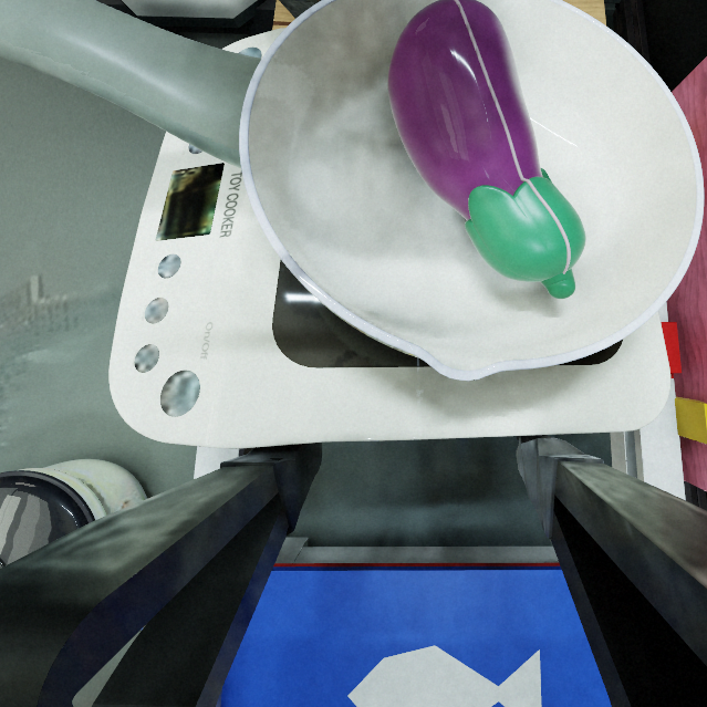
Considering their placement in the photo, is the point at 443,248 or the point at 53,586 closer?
the point at 53,586

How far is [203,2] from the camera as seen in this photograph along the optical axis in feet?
0.954

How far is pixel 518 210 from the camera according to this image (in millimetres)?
69

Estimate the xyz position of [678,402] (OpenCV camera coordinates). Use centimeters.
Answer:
(16.5, 2.4, 13.9)

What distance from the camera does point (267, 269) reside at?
106 millimetres

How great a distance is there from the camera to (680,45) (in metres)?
0.193

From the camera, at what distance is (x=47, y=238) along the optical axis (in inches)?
14.36

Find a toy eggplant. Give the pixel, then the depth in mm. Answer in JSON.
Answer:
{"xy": [466, 156], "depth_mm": 71}

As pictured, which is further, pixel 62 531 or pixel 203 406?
pixel 62 531

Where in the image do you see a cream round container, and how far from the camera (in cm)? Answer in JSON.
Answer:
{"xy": [92, 477], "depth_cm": 31.3}

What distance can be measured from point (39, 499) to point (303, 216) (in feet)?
0.932

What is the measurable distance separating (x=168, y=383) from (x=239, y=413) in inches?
0.92

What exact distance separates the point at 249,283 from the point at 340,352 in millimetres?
34

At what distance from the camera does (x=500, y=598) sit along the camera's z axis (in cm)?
17.1

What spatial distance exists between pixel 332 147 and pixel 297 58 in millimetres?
24

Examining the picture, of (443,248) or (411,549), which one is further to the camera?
(411,549)

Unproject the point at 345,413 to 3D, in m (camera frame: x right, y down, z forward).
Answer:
(0.001, 0.014, 0.099)

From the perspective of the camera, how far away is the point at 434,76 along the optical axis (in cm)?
6.9

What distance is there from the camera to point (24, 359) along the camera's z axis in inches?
14.47
